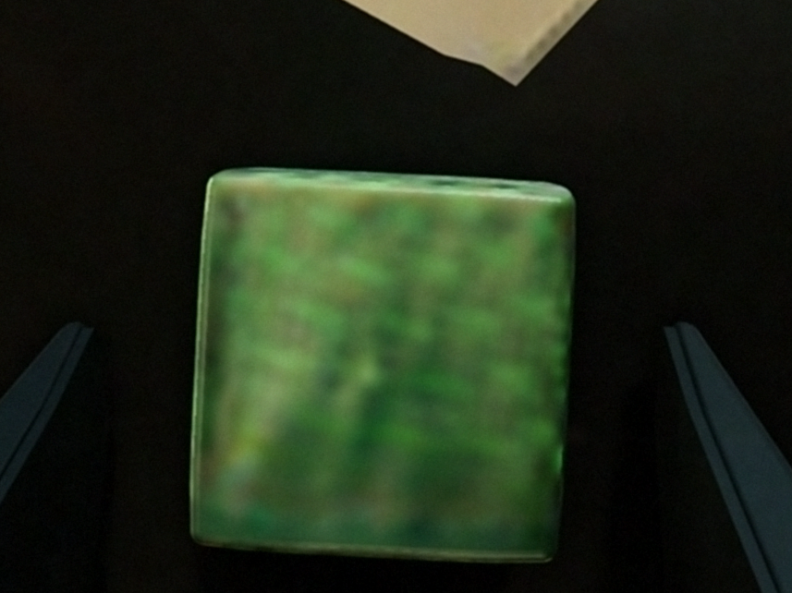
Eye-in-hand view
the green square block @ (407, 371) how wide 2.9cm
